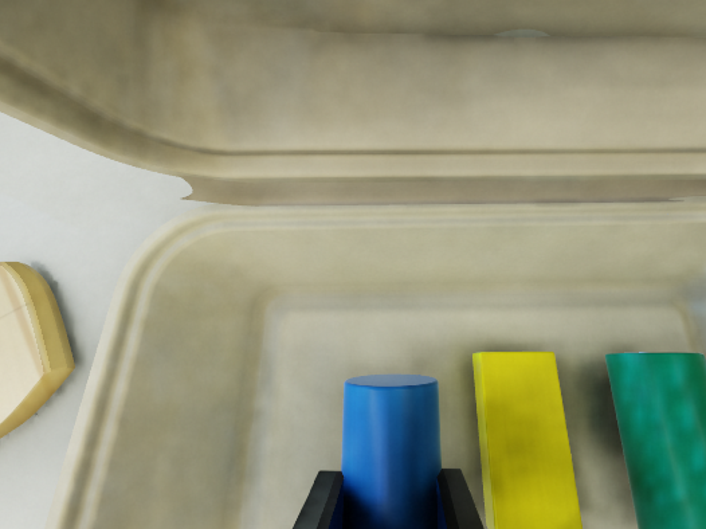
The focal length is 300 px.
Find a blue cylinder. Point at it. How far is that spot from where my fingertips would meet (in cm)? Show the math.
Where the fingertips would meet: at (392, 508), depth ~ 8.0 cm
Blue cylinder: at (404, 416), depth ~ 7.4 cm
Ahead = object depth - fingertip depth = 7.4 - 8.0 = -0.6 cm
Right of the fingertips ~ 0.3 cm
Down from the fingertips ~ -2.8 cm
Total distance = sqrt(ahead**2 + right**2 + down**2) = sqrt((-0.6)**2 + 0.3**2 + (-2.8)**2) = 2.9 cm
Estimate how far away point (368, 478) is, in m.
0.071
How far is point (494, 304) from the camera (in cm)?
12.9
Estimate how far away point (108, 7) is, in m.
0.061
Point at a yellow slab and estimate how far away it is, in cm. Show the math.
Pixel: (530, 463)
Edges: (480, 452), (568, 444)
Size in the image = sqrt((568 - 480)**2 + (452 - 444)**2) = 88 px
Actual size ~ 2.9 cm
Depth = focal length * actual size / size in the image = 300 * 2.9 / 88 = 9.9 cm
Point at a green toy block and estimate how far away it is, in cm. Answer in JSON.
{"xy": [673, 427], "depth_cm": 9.0}
